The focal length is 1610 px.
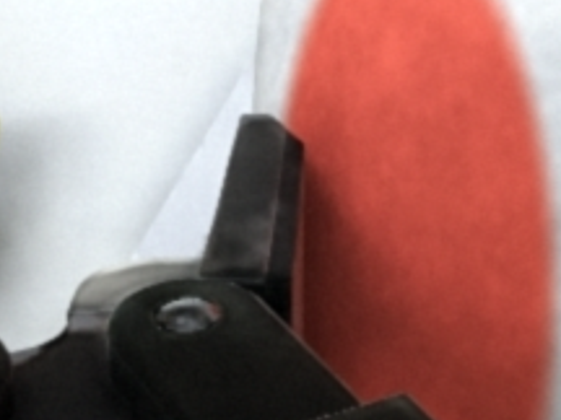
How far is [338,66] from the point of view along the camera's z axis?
0.14 m

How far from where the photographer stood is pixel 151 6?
12.28 inches

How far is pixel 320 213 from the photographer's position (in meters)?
0.15

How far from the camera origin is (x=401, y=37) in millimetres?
138

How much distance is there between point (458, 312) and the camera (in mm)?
134

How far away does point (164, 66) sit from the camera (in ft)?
1.03

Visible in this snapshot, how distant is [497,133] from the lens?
0.432 feet

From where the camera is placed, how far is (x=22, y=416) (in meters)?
0.12

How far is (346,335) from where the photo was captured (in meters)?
0.15
